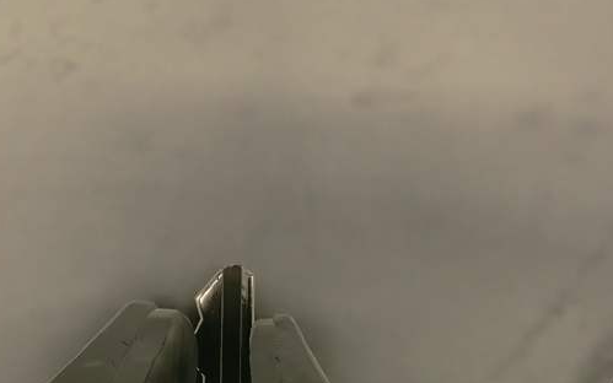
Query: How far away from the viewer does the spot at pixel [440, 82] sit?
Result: 15.5 centimeters
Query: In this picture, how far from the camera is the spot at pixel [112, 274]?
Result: 15.4 centimeters
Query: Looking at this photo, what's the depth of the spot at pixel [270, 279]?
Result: 15.5 centimeters
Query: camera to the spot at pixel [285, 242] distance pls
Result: 15.5 centimeters
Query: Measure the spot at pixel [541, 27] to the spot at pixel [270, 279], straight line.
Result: 4.8 centimeters
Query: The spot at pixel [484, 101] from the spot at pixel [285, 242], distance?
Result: 3.2 centimeters
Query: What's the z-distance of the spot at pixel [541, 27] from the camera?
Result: 15.5 centimeters
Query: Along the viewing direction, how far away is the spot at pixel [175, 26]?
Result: 15.3 centimeters
